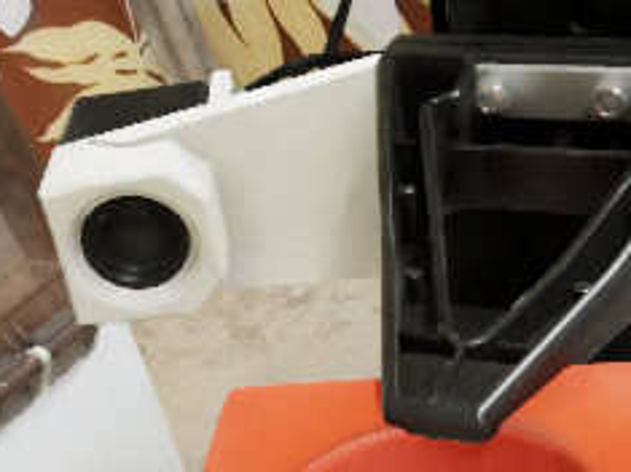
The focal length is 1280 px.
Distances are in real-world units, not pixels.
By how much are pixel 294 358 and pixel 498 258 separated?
0.412 meters

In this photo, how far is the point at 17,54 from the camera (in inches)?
32.58

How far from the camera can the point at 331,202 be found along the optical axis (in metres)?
0.260

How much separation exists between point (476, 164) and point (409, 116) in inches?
0.74

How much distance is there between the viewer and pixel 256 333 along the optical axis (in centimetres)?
68.3

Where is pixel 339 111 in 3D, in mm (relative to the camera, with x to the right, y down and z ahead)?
(5, -24, 251)

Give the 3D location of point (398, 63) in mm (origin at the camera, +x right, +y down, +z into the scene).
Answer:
(14, -29, 215)

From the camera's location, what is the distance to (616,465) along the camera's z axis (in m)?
0.149

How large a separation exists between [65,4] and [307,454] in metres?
0.753

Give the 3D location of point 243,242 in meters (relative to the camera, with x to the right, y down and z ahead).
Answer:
(-0.015, 0.001, 0.262)

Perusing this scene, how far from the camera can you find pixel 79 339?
1.383 ft

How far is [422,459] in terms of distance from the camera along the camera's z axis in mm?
164

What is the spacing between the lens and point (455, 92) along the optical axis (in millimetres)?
204

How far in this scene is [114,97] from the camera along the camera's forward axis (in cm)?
27.6

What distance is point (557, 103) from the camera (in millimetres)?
204
